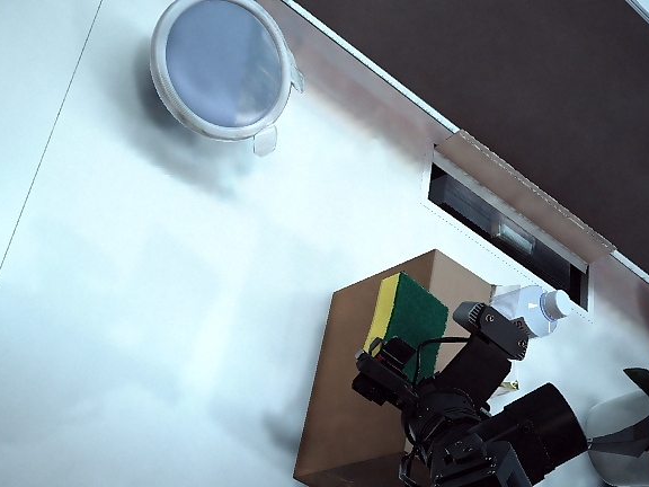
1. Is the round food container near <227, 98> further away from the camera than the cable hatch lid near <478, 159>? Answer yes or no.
No
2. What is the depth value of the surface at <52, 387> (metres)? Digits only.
0.93
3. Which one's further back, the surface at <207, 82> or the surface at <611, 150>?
surface at <611, 150>
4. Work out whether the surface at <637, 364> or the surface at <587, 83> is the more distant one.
surface at <637, 364>
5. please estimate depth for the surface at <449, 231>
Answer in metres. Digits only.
1.40
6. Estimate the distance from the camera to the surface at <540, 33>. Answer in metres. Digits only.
1.27
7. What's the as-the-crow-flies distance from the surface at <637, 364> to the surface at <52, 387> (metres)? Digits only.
1.03
